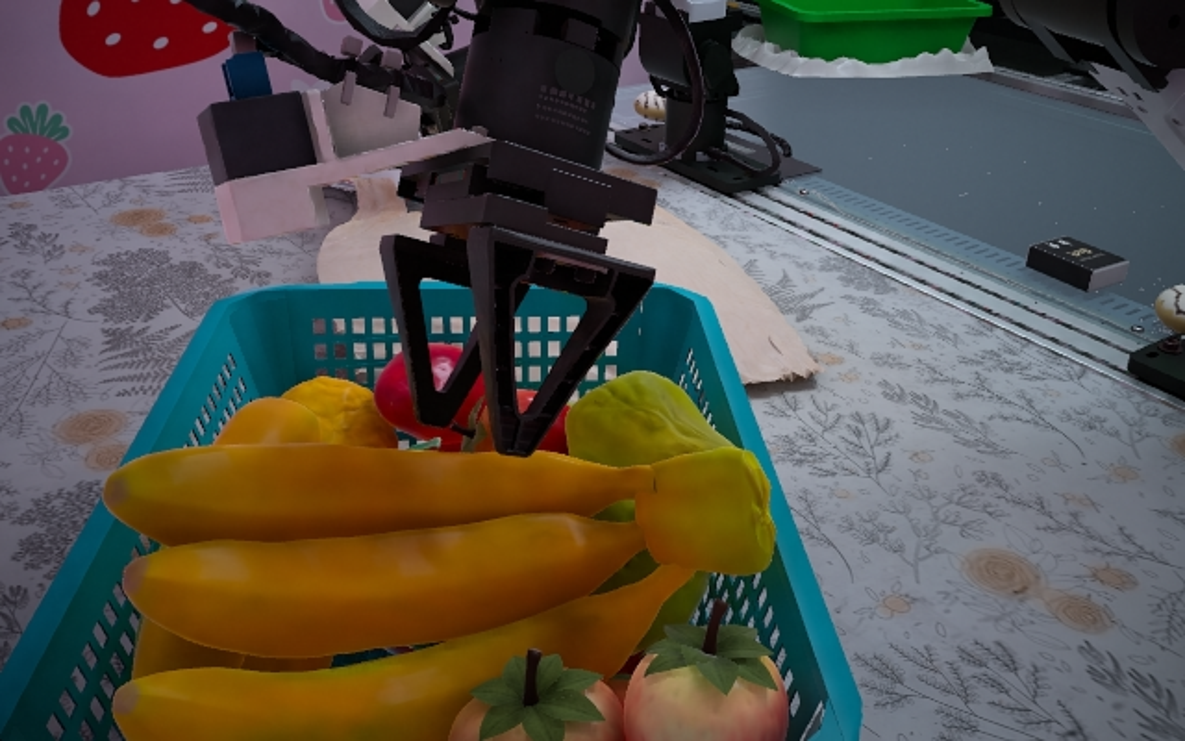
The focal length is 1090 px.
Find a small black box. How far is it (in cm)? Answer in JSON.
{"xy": [1095, 262], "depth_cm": 86.4}
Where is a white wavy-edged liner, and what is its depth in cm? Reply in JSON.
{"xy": [787, 63], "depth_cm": 146.0}
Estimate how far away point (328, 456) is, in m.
0.370
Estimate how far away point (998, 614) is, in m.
0.528
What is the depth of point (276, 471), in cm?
34.7
